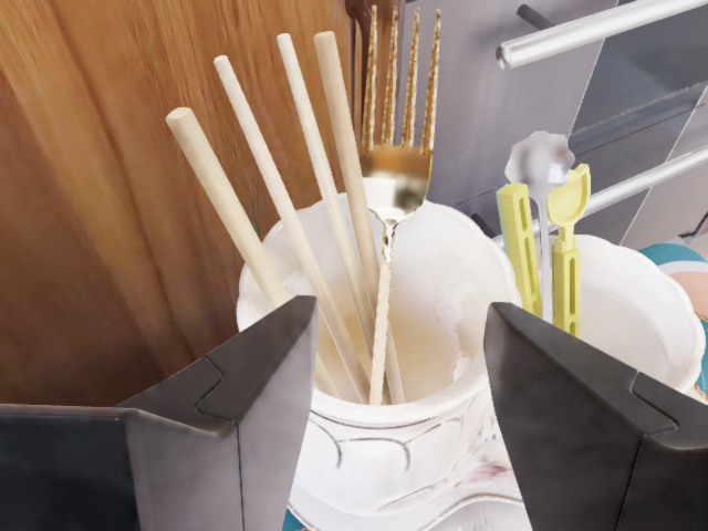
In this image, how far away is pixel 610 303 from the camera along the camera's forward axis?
281 mm

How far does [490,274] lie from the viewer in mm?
201

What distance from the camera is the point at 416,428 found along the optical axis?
183 millimetres

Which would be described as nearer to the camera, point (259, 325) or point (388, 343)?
point (259, 325)

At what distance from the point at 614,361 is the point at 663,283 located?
18.6 centimetres

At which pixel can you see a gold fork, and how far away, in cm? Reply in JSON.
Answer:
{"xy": [399, 197], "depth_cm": 21.1}

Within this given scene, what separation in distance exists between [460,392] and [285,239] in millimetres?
85

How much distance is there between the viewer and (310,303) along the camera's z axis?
0.336 ft

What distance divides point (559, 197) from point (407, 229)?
6.6cm

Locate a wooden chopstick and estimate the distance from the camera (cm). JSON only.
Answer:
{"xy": [350, 253], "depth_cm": 21.8}

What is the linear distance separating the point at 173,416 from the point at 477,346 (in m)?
0.186

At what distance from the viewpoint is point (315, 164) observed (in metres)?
0.196

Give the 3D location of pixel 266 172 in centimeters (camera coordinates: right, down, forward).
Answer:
(-2.8, -3.0, 18.3)

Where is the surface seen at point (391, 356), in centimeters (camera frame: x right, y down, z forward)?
(1.6, 3.9, 24.5)

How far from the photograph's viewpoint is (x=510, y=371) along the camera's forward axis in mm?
94

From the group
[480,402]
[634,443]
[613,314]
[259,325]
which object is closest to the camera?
[634,443]

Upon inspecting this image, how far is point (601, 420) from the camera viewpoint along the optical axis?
0.067 m

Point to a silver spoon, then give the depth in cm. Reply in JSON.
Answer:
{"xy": [533, 156], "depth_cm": 22.2}

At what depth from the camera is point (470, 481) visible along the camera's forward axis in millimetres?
253

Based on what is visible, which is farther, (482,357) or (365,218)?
(365,218)
